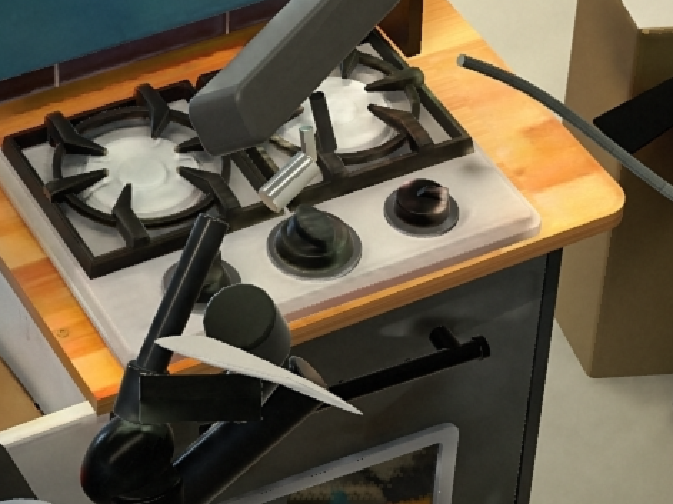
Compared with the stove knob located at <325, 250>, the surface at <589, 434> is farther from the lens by seventy centimetres.
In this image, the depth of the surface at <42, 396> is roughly one hundred seventy-four centimetres.
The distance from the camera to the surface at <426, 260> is one hundred seventy-two centimetres.
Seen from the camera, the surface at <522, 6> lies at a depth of two hundred eighty-five centimetres.
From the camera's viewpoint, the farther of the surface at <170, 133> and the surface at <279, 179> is the surface at <170, 133>.
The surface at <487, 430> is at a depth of one hundred eighty-nine centimetres.
